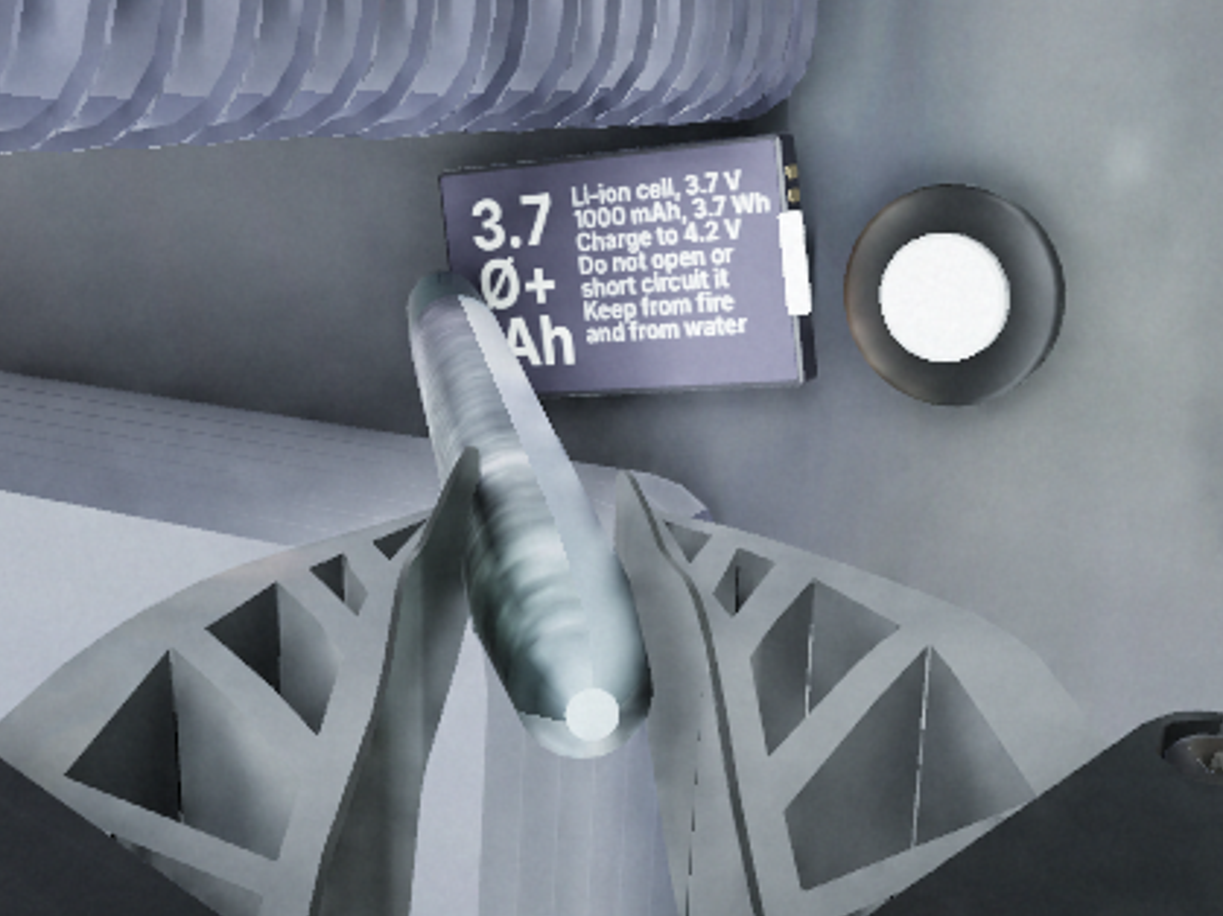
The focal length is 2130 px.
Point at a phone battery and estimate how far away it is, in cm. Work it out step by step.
Pixel: (681, 275)
Endpoints: (615, 151), (642, 393)
Size in the image = √((642 - 615)² + (393 - 151)²) = 244 px
Real size ≈ 3.2 cm
Depth = focal length · real size / size in the image = 2130 · 3.2 / 244 = 27.9 cm
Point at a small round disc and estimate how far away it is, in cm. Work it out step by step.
Pixel: (926, 328)
Endpoints: (844, 294), (1065, 294)
Size in the image = 1065 - 844 = 221 px
Real size ≈ 2.8 cm
Depth = focal length · real size / size in the image = 2130 · 2.8 / 221 = 27.0 cm
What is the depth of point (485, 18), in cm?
19.9
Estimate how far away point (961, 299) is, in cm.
25.8
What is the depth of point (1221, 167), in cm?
24.8
